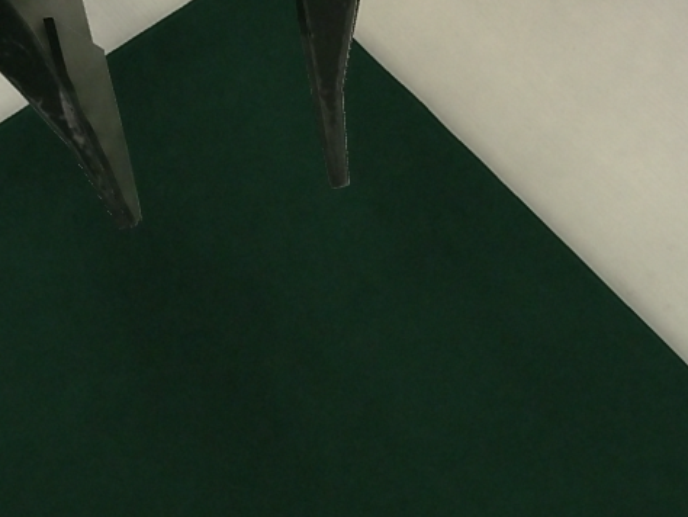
<question>Quick one: depth of pixel 87,124?
A. 431 millimetres
B. 288 millimetres</question>
<answer>B. 288 millimetres</answer>
<question>From the camera, how far is pixel 151,83?
A. 280 millimetres
B. 488 millimetres</question>
<answer>B. 488 millimetres</answer>
<question>Guess how far pixel 576,324 is from the lens.
A. 323 millimetres
B. 461 millimetres</question>
<answer>B. 461 millimetres</answer>
<question>What depth does the camera see pixel 346,471 at?
A. 132 millimetres
B. 239 millimetres
C. 435 millimetres</question>
<answer>C. 435 millimetres</answer>
<question>What's the as-the-crow-flies distance from pixel 346,471 to pixel 620,408?
A. 69 millimetres
B. 126 millimetres</question>
<answer>B. 126 millimetres</answer>
<question>How far from the camera would you say pixel 430,275 is?
A. 472 millimetres
B. 270 millimetres</question>
<answer>A. 472 millimetres</answer>
<question>How far back from the lens is pixel 232,263?
A. 236 millimetres
B. 464 millimetres
C. 1793 millimetres
D. 912 millimetres</question>
<answer>B. 464 millimetres</answer>
